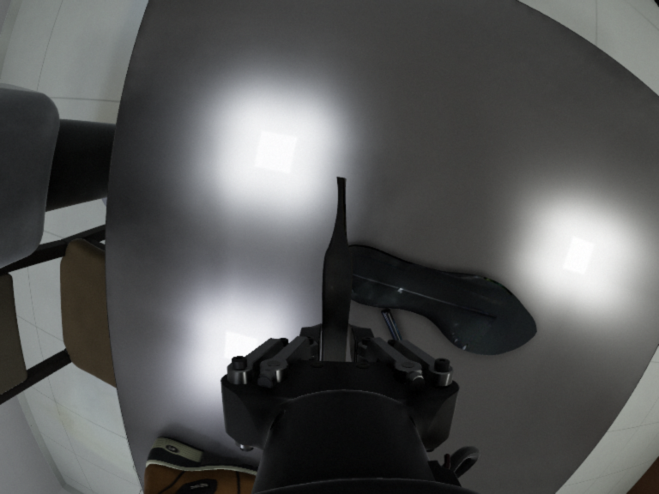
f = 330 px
To center on the dark insole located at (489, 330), the arm must translate right.
Judging by the wrist camera, the tool tip reaches alignment with the dark insole by moving down.
Depth-wise, along the approach, the dark insole lies in front of the fingers by 10.7 centimeters.
